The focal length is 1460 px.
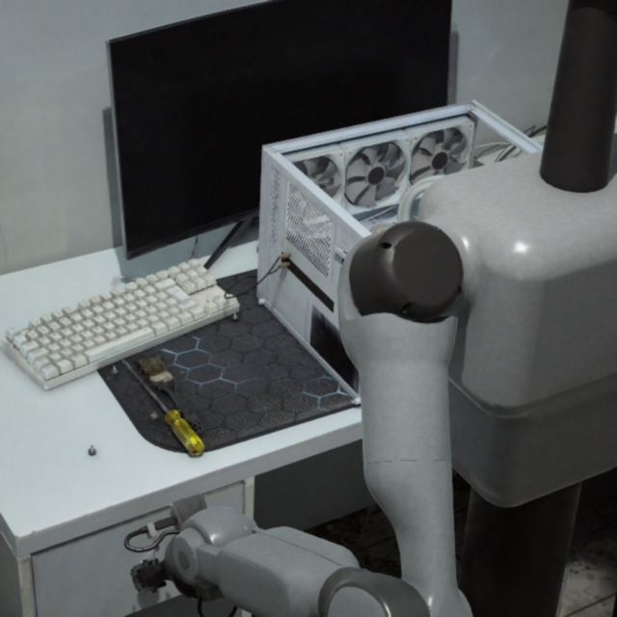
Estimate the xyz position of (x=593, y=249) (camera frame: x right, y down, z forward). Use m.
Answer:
(0.286, -0.060, 1.464)

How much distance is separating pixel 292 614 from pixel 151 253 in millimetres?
1043

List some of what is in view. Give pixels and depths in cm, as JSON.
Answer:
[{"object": "black handled paint brush", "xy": [154, 366], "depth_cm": 215.5}, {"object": "yellow handled screwdriver", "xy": [192, 439], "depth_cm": 199.5}, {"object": "white keyboard", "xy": [92, 338], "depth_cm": 217.8}]

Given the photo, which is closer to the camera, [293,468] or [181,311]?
[181,311]

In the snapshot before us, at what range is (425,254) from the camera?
1441mm

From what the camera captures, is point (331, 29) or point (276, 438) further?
point (331, 29)

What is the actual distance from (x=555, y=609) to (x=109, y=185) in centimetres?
103.1

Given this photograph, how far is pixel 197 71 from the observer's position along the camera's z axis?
221.7cm

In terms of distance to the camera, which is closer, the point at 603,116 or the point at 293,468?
the point at 603,116

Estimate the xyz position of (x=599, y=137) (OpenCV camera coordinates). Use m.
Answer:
(0.299, -0.176, 1.500)

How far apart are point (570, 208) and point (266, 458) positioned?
0.701 meters

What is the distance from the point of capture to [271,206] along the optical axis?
2221 mm

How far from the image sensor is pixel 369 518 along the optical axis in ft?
10.329

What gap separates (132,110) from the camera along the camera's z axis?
7.124ft

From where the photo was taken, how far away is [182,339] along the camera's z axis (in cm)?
223.4

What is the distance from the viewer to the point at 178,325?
7.315 feet

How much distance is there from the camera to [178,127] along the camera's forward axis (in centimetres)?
224.0

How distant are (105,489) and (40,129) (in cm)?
64.1
